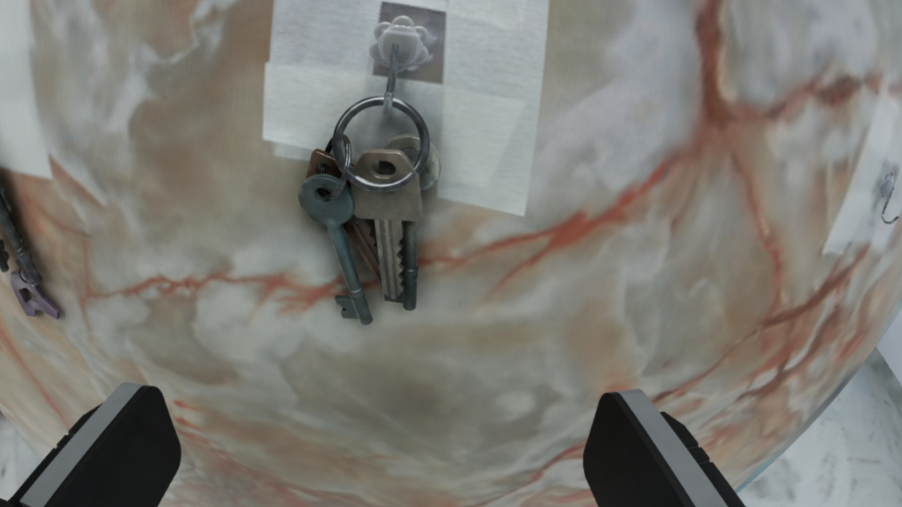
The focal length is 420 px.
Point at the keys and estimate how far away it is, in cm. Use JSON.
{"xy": [395, 220], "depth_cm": 14.6}
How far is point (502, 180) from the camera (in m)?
0.155
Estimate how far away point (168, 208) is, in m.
0.163
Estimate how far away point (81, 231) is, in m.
0.169
